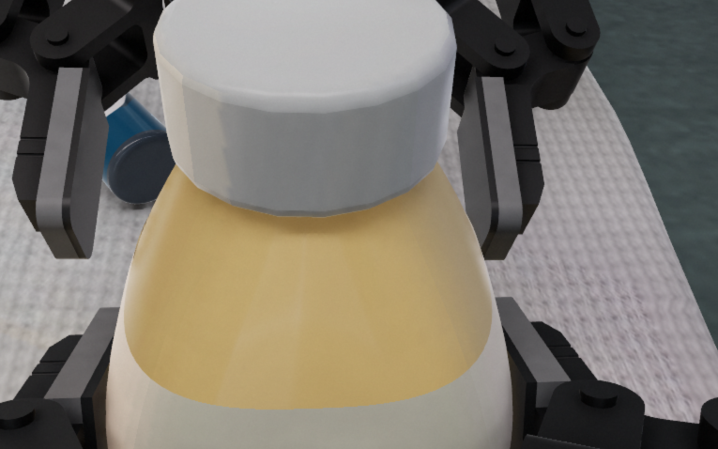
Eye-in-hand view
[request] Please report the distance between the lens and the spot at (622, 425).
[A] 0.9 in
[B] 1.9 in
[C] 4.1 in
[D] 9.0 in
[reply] [C] 4.1 in
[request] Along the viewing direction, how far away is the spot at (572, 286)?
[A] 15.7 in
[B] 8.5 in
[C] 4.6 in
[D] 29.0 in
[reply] [A] 15.7 in
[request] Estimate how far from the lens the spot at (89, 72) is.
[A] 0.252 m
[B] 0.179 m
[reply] [B] 0.179 m
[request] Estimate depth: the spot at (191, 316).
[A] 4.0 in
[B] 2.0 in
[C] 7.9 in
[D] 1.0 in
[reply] [A] 4.0 in
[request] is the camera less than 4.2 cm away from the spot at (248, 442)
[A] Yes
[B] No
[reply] [B] No
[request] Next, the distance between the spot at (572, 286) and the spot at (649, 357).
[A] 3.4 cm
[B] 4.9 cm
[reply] [B] 4.9 cm
